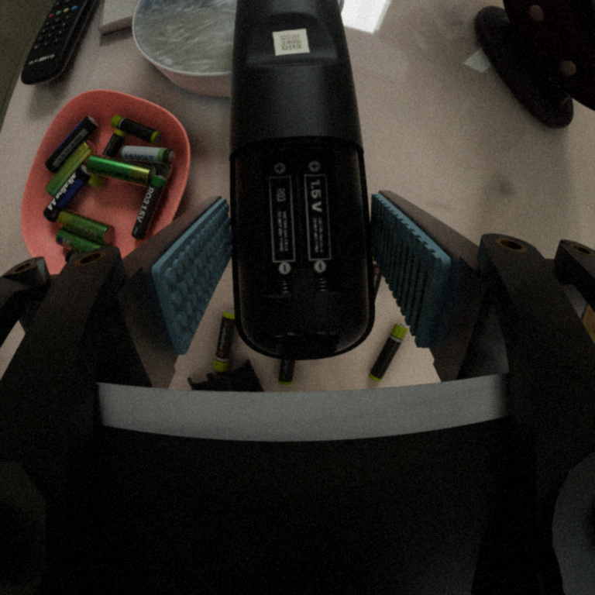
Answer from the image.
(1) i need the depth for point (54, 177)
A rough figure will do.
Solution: 7in
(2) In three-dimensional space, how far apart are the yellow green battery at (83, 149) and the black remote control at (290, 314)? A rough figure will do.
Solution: 8in
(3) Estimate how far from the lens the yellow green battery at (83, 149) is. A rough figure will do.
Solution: 6in
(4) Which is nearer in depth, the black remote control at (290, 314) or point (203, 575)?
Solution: point (203, 575)
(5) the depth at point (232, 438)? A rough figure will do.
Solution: 1in
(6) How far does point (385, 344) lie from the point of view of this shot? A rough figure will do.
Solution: 8in
